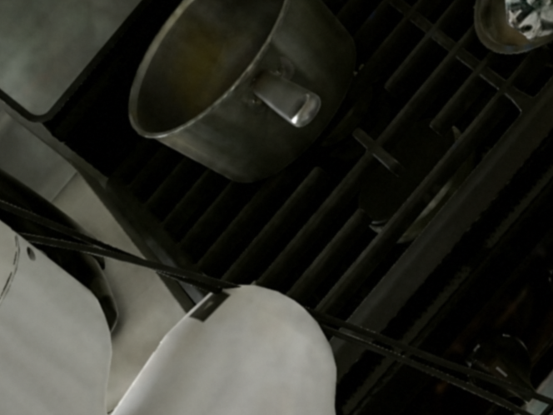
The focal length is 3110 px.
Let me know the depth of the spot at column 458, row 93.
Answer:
Around 8.0 feet
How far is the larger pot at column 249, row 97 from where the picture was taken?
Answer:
Around 8.2 feet
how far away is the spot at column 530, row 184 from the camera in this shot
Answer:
Around 7.7 feet
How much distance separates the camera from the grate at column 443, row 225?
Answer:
Around 7.7 feet
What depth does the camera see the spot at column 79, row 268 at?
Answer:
Around 9.0 feet
